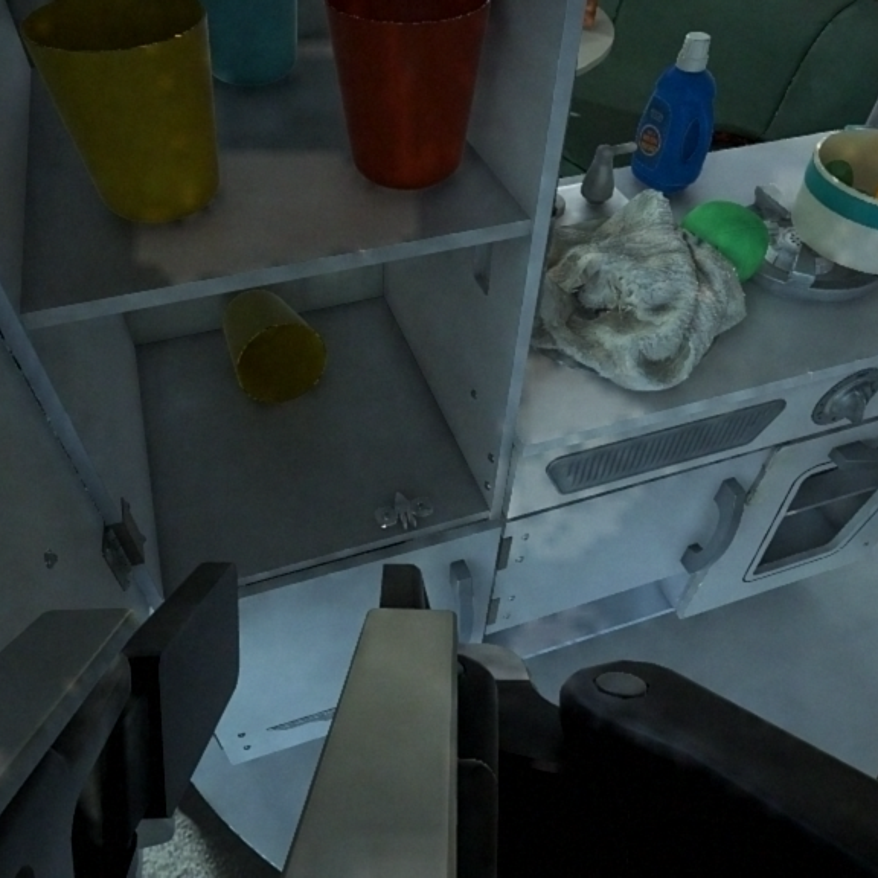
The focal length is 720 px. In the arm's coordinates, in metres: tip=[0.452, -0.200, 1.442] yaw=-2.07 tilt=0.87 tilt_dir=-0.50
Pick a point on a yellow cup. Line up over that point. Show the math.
Yellow cup: at (131, 70)
Spot straight below the gripper: below the image
Error right in the image: about -0.093 m
Error up in the image: about 0.241 m
Image right, in the arm's axes = (cos(yaw), sin(yaw)) = (cos(-2.07), sin(-2.07)) = (-0.479, -0.878)
Image up, in the arm's axes = (-sin(yaw), cos(yaw)) = (0.878, -0.479)
Move = error right * image right + error up * image up = -0.093 * (-0.479, -0.878) + 0.241 * (0.878, -0.479) = (0.256, -0.034) m
Target = tip + move = (0.452, -0.200) + (0.256, -0.034) = (0.708, -0.234) m
Distance to move = sqrt(0.256^2 + (-0.034)^2) = 0.258 m
Lined up already (within 0.02 m)? 0.258 >= 0.02, so no
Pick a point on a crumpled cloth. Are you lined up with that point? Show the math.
Crumpled cloth: at (644, 299)
Spot straight below the gripper: below the image
Error right in the image: about 0.184 m
Error up in the image: about 0.353 m
Image right, in the arm's axes = (cos(yaw), sin(yaw)) = (cos(-2.07), sin(-2.07)) = (-0.479, -0.878)
Image up, in the arm's axes = (-sin(yaw), cos(yaw)) = (0.878, -0.479)
Move = error right * image right + error up * image up = 0.184 * (-0.479, -0.878) + 0.353 * (0.878, -0.479) = (0.222, -0.331) m
Target = tip + move = (0.452, -0.200) + (0.222, -0.331) = (0.674, -0.531) m
Distance to move = sqrt(0.222^2 + (-0.331)^2) = 0.399 m
Lined up (within 0.02 m)? 0.399 >= 0.02, so no
